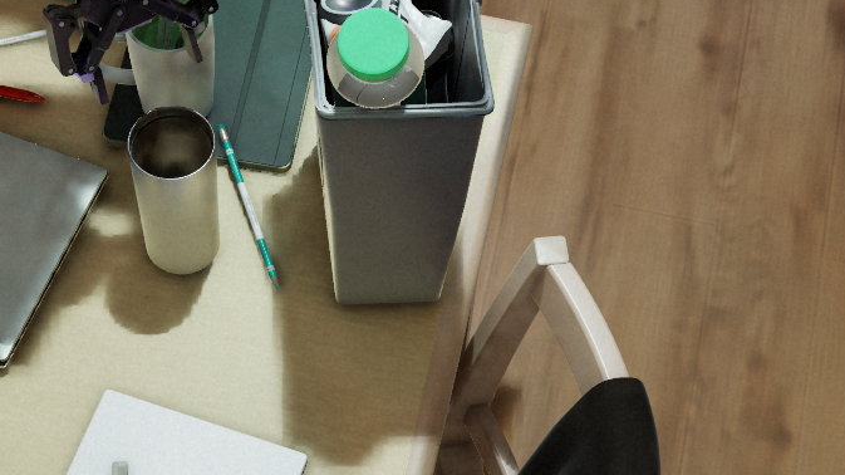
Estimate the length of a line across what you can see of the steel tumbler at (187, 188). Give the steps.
Actual size ≈ 7.5 cm
Endpoints: (135, 192), (217, 187)
Size in pixels = √((217 − 135)² + (192 − 187)²) = 82 px
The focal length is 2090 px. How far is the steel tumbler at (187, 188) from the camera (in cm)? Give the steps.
Distance = focal length × actual size / size in pixels = 2090 × 7.5 / 82 = 191.2 cm
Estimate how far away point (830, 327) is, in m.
2.921
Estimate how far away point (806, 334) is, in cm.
291.2
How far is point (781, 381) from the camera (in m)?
2.873
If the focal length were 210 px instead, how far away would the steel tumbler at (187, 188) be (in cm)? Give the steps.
Distance = focal length × actual size / size in pixels = 210 × 7.5 / 82 = 19.2 cm
